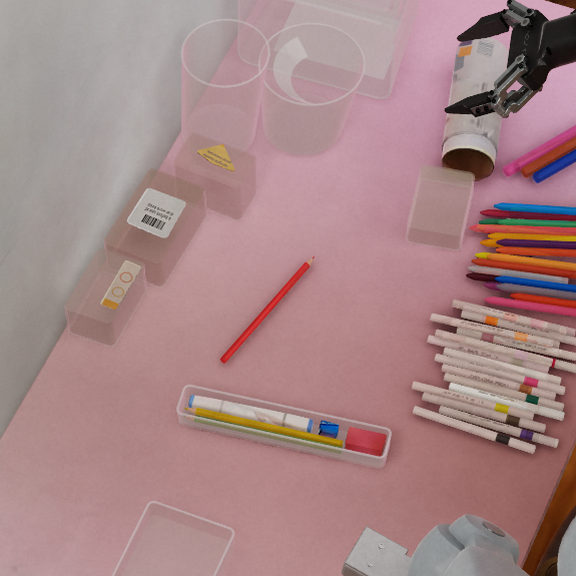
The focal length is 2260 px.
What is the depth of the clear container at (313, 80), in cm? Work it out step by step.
True size ≈ 15.1 cm
Opposite edges: (305, 156), (320, 23)
Apparent size = √((320 − 305)² + (156 − 23)²) = 134 px
Depth = focal length × true size ÷ apparent size = 2260 × 15.1 ÷ 134 = 254.7 cm
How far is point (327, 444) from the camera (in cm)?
233.2
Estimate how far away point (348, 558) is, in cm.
193.9
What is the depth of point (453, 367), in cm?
238.9
